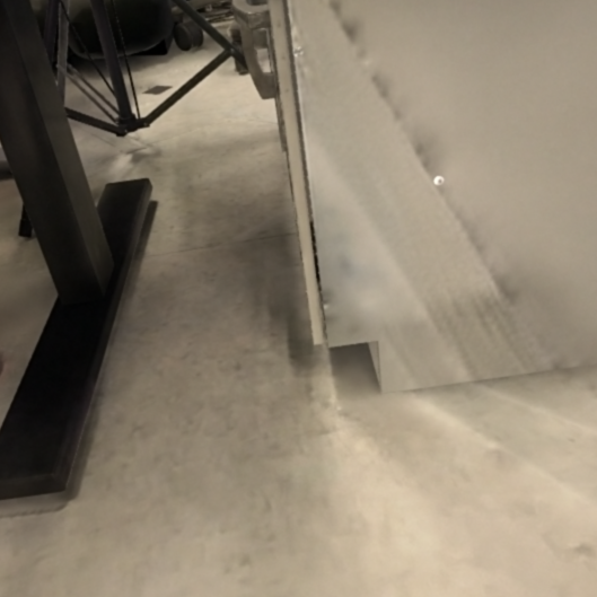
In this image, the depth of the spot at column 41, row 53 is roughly 68.6 cm.
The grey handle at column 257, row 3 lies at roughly 60.3 cm from the camera.
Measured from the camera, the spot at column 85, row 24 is 168.3 cm away.
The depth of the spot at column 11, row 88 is 64.5 cm.
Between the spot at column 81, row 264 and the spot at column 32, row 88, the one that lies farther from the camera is the spot at column 81, row 264.
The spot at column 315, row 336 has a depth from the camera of 60.4 cm.
